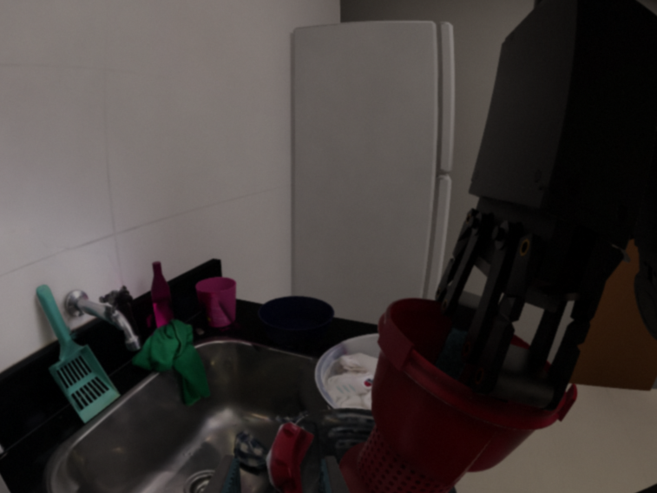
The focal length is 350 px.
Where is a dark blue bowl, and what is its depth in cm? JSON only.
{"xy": [294, 318], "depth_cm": 82.6}
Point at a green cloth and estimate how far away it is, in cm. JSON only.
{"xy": [175, 337], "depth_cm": 68.0}
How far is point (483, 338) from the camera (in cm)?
11.6
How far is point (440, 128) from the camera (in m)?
1.06
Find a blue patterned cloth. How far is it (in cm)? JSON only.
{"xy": [255, 458], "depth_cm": 65.0}
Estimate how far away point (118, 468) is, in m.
0.51
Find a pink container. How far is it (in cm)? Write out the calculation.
Position in the image: (221, 302)
Edges: (198, 302), (235, 302)
Size in pixels = 235 - 198 = 37 px
Actual size ≈ 8.6 cm
Depth = focal length × actual size / size in pixels = 350 × 8.6 / 37 = 81.4 cm
